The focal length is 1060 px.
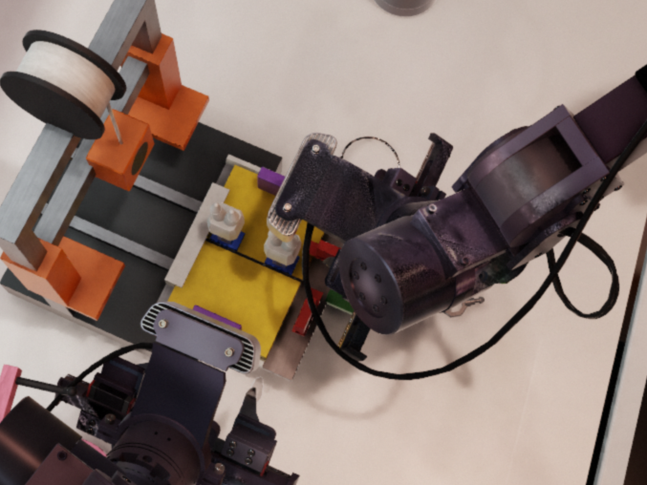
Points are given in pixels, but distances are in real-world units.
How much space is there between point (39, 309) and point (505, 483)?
1.347 ft

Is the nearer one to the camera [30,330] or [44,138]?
[44,138]

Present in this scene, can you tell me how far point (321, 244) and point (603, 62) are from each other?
0.336 m

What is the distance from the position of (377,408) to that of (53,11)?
0.464 m

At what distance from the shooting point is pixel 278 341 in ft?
2.734

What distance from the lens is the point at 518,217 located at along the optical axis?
0.583 m

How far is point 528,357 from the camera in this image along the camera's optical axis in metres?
0.889

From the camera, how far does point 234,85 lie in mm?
948

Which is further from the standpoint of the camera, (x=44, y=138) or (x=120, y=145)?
(x=120, y=145)

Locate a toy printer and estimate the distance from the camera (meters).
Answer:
(128, 146), 0.736 meters

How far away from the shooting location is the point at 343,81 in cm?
95.4

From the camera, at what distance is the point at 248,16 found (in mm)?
969

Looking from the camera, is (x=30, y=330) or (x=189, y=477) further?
(x=30, y=330)

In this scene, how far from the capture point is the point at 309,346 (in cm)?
88.3

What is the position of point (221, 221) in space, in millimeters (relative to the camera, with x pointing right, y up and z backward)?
(-77, 16, -797)

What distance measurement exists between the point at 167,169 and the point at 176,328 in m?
0.265

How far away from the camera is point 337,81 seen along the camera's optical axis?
3.130ft

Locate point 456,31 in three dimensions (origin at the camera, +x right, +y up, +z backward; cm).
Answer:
(12.1, 19.2, -97.4)
